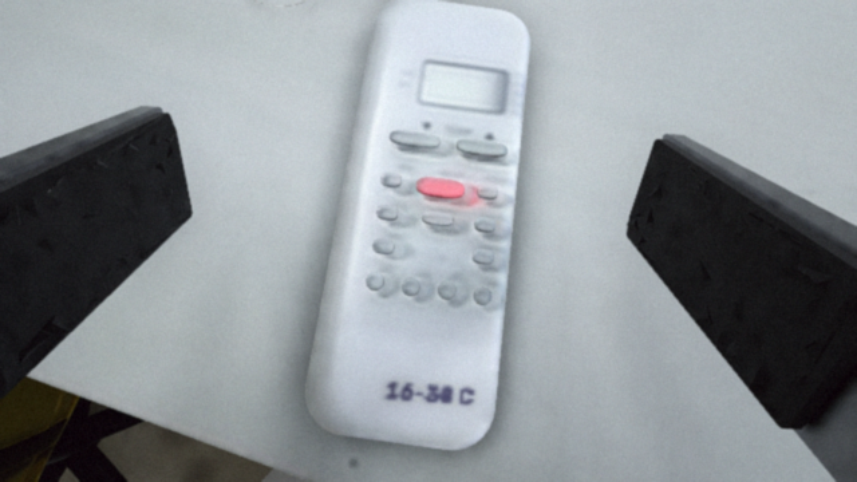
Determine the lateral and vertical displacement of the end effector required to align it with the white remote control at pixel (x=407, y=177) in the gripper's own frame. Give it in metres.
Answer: Move 0.003 metres left and 0.014 metres down.
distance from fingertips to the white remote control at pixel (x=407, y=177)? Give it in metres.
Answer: That's about 0.039 metres.
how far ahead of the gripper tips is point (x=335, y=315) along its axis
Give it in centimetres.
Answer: 0.9 centimetres or so.
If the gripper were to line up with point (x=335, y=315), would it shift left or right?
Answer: Should be left.
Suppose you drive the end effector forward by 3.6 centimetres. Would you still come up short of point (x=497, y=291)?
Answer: No.
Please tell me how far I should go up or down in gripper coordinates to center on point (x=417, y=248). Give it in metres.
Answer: Go 0.030 metres down.
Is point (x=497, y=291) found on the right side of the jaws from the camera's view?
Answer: Yes.
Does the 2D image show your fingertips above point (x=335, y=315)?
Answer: Yes.
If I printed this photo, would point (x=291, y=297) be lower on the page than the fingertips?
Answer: Yes.
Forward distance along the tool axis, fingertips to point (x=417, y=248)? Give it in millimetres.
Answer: Roughly 22 millimetres ahead of the tips.
